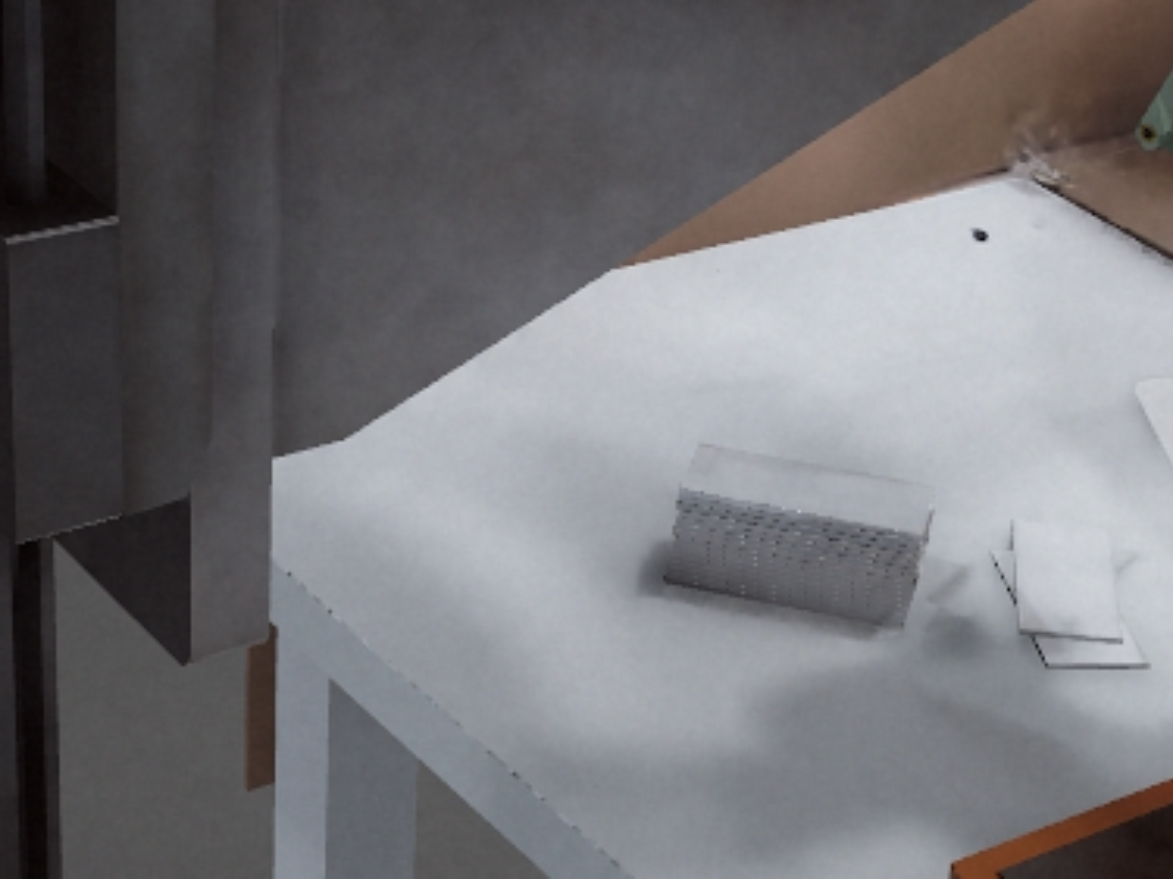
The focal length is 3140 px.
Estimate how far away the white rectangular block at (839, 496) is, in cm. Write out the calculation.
True size ≈ 8.3 cm
Edges: (688, 468), (928, 513)
Apparent size = √((928 - 688)² + (513 - 468)²) = 244 px
Depth = focal length · true size / apparent size = 3140 · 8.3 / 244 = 106.8 cm
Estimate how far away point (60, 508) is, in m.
0.39
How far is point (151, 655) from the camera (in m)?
2.34
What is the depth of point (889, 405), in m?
1.19
